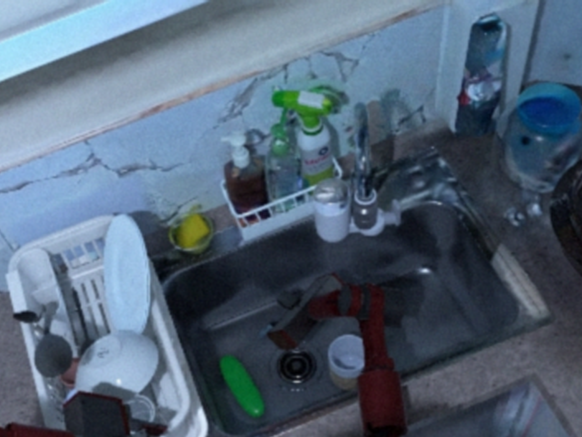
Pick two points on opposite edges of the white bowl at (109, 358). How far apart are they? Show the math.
True span ≈ 11.9 cm
Edge pixels: (82, 357), (154, 373)
Span in pixels = √((154 − 82)² + (373 − 357)²) = 74 px
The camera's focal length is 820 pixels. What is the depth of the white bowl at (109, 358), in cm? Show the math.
Depth = focal length × true span ÷ span in pixels = 820 × 11.9 ÷ 74 = 131.9 cm
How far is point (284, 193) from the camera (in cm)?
154.6
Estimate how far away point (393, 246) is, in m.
1.651
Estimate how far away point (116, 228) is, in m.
1.422
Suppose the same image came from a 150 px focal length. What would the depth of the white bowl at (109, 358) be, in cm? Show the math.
Depth = focal length × true span ÷ span in pixels = 150 × 11.9 ÷ 74 = 24.1 cm
